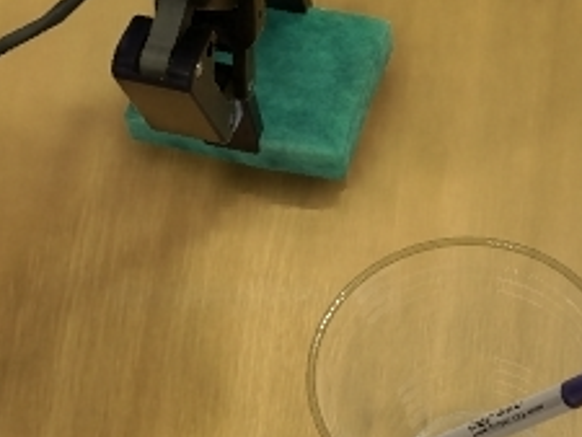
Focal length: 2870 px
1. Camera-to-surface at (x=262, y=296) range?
Somewhere near 98.7 cm.
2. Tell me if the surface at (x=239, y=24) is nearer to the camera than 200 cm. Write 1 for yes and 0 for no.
1
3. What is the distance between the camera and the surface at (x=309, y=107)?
Somewhere near 99.7 cm.
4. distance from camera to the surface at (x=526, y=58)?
Estimated at 102.9 cm.
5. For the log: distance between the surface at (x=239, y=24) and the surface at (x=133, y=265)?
It comes to 10.8 cm.
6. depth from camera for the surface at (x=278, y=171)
Somewhere near 101.4 cm.
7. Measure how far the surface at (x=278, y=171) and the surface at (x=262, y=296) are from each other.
I'd say 5.1 cm.
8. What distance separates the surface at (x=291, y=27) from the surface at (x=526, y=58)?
The distance is about 8.6 cm.
